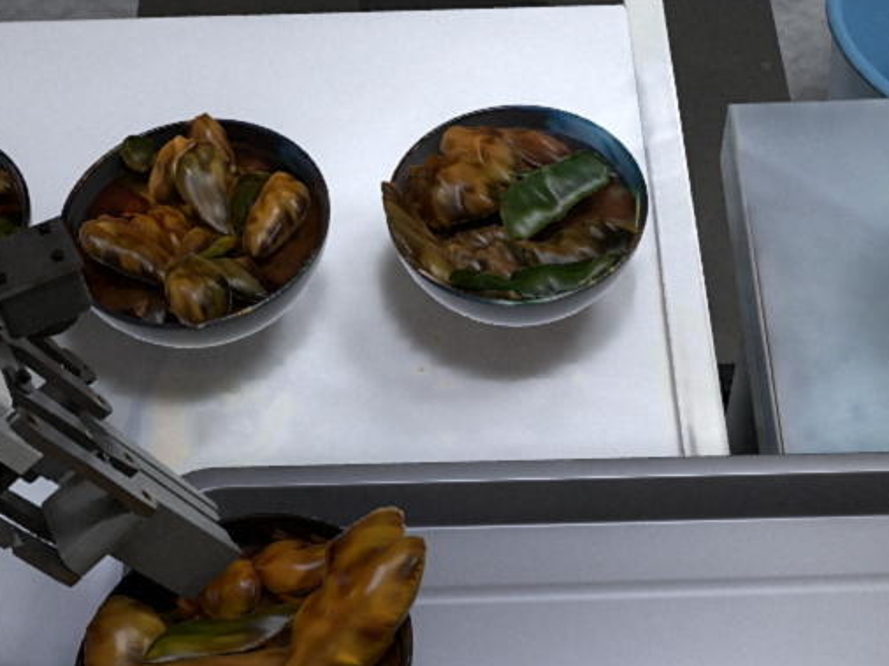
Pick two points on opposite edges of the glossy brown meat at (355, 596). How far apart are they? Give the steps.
True size ≈ 2.9 cm
Edge pixels: (323, 582), (405, 617)
Size in the image = √((405 − 323)² + (617 − 582)²) = 89 px
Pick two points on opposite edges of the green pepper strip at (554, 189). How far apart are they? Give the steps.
True size ≈ 5.1 cm
Edge pixels: (502, 220), (605, 161)
Size in the image = √((605 − 502)² + (220 − 161)²) = 119 px
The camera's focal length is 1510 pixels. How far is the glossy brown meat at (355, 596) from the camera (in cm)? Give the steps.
Depth = focal length × true size / size in the image = 1510 × 2.9 / 89 = 49.2 cm
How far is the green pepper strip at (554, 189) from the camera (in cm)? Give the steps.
Depth = focal length × true size / size in the image = 1510 × 5.1 / 119 = 64.7 cm
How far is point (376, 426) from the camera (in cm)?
61.9
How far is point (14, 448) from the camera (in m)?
0.41
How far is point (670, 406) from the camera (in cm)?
63.3
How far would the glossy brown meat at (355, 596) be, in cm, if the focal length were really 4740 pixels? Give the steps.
Depth = focal length × true size / size in the image = 4740 × 2.9 / 89 = 154.4 cm
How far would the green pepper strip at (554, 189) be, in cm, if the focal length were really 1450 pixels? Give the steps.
Depth = focal length × true size / size in the image = 1450 × 5.1 / 119 = 62.1 cm
